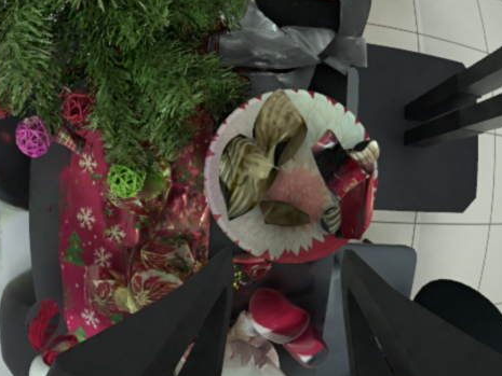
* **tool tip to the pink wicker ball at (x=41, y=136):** 29.0 centimetres
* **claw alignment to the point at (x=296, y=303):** 1.4 centimetres to the right, 29.4 centimetres down
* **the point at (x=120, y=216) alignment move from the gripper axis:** 27.9 centimetres to the left, 17.6 centimetres down
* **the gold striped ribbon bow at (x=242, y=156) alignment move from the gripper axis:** 3.7 centimetres to the left, 1.0 centimetres down
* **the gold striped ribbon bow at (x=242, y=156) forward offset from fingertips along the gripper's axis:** 12.3 centimetres
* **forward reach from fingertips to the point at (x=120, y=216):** 25.1 centimetres
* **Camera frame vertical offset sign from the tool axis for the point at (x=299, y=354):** down
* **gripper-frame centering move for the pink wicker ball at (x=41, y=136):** 26.0 centimetres to the left, 1.1 centimetres up
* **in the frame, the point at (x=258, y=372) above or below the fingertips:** below
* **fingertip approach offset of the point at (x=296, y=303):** 19.8 centimetres
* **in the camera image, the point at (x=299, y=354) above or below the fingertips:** below
